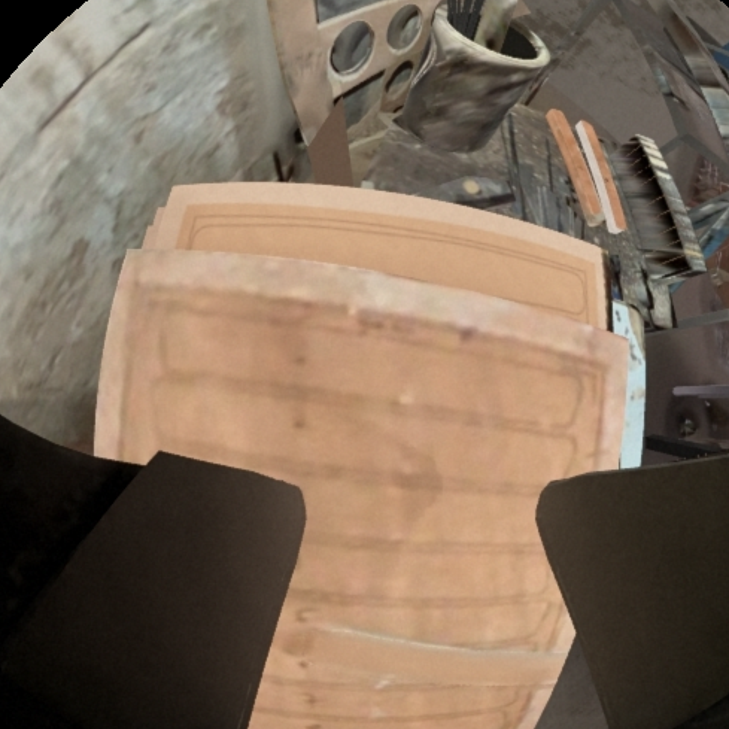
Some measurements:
what's the real distance the spot at x=401, y=489 to the spot at x=455, y=585
Measure in inches. -> 1.8 inches
What's the z-distance of the spot at x=525, y=430 from the camera? Measure in inches. -> 4.7 inches
how far is it the mottled grey-brown container at x=491, y=82 to the spot at x=525, y=430
Measure in inches. -> 11.2 inches
What's the distance from my viewpoint to the mottled grey-brown container at x=491, y=82? Measure in inches. -> 8.6 inches
